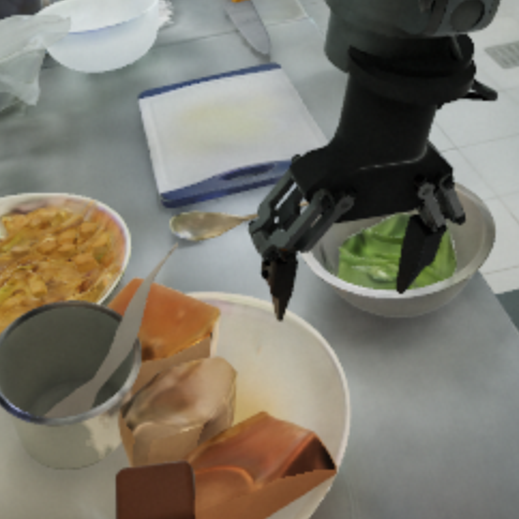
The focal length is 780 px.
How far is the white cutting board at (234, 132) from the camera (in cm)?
93.7
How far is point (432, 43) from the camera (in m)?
0.37
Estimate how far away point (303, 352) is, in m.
0.59
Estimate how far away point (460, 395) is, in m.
0.58
